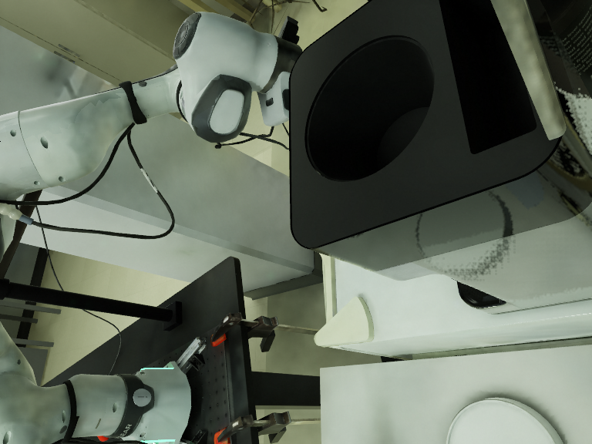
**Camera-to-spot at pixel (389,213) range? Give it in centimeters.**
The spot at pixel (389,213) is at a depth of 28.9 centimetres.

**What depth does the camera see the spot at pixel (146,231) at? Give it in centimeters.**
Along the camera's viewing axis, the spot at pixel (146,231) is 142.5 centimetres out.

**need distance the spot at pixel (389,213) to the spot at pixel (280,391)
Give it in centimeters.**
Taking depth into account, the spot at pixel (389,213) and the spot at pixel (280,391) are 85.8 centimetres apart.

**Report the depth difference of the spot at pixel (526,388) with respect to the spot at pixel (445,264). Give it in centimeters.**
The difference in camera distance, the spot at pixel (526,388) minus the spot at pixel (445,264), is 26.5 centimetres.

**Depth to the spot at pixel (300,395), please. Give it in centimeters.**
The spot at pixel (300,395) has a depth from the camera of 107.7 centimetres.

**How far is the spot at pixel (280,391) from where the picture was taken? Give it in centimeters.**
By my estimate, the spot at pixel (280,391) is 103.9 centimetres from the camera.

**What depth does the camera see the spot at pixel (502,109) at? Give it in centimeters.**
Measured from the camera, the spot at pixel (502,109) is 33.8 centimetres away.

